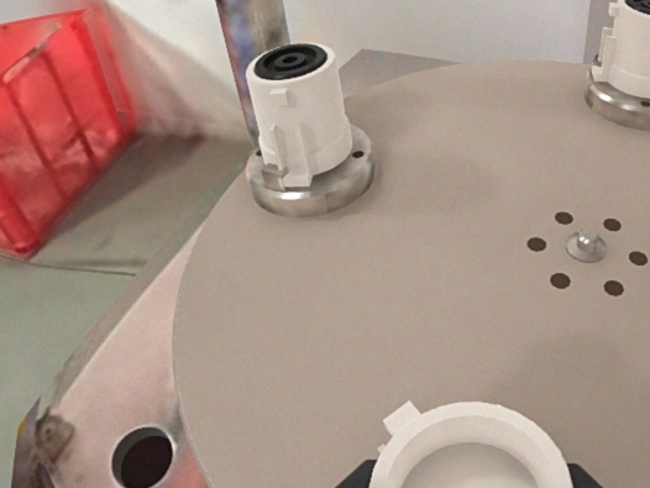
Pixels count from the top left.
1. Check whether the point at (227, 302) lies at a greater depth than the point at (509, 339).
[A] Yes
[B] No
[A]
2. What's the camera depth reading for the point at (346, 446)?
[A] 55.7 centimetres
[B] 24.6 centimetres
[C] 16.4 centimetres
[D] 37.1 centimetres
[C]
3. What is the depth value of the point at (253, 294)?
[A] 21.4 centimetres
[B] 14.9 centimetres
[A]
